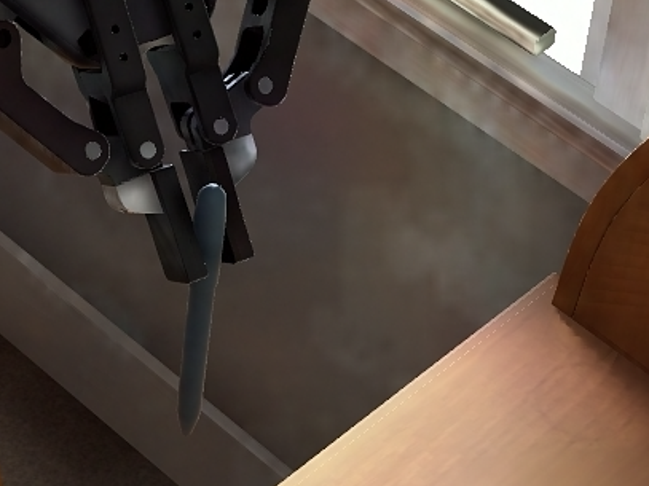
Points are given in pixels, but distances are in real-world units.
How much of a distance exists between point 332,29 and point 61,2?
1.149m

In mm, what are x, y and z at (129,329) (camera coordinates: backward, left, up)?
(-2387, 185, -82)

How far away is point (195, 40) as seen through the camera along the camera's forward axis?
775 millimetres

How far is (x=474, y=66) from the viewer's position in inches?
68.04

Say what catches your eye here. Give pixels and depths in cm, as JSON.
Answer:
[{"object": "pen", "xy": [211, 241], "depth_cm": 78.6}]

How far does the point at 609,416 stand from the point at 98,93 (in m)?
0.867

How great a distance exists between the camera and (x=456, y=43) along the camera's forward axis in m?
1.735

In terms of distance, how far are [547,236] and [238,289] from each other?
433mm

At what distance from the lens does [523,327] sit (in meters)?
1.643

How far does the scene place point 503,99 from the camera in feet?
5.663

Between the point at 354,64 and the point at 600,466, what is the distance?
0.462m

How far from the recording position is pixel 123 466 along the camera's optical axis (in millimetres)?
2461

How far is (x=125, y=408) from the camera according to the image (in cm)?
244.5

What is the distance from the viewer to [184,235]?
2.575ft

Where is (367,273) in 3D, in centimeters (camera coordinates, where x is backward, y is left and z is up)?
(-204.2, -3.5, -2.5)
